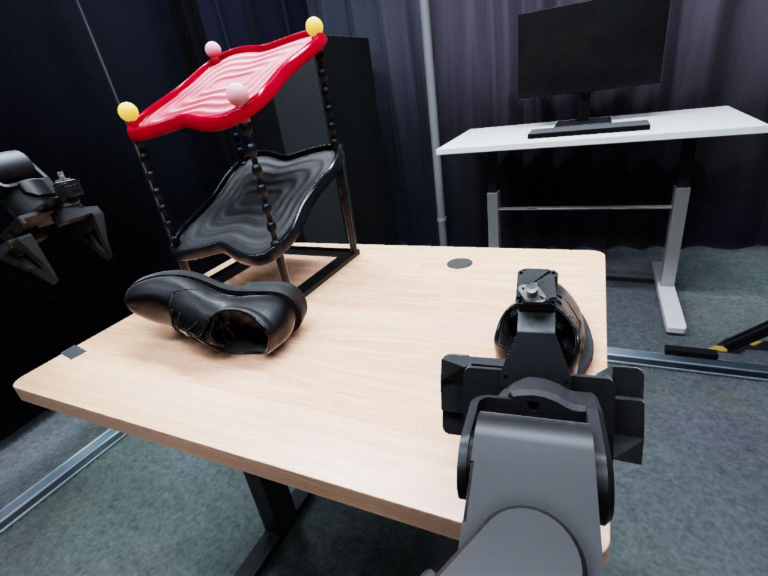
Between the black shoe at (212,303) and the shoe rack, which is at greater depth? the shoe rack
Longest side of the black shoe at (212,303) — how long? Use cm. about 27.2cm
What is the Euclidean distance between the black shoe at (212,303) and the shoe rack at (271,188)? Use cm. about 32.7cm
